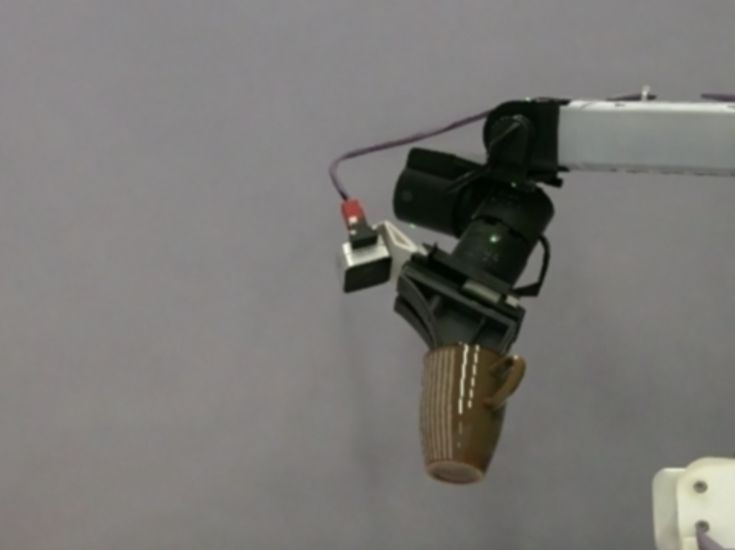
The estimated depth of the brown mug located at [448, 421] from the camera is 87 centimeters.
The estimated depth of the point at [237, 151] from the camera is 120 centimeters.
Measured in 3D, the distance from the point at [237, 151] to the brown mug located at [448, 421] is 43 centimeters.
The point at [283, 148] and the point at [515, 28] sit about 25 centimeters from each other.
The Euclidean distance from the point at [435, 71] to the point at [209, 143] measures 23 centimeters.
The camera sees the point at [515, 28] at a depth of 120 centimeters.
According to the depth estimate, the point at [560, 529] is 127 centimeters from the camera.
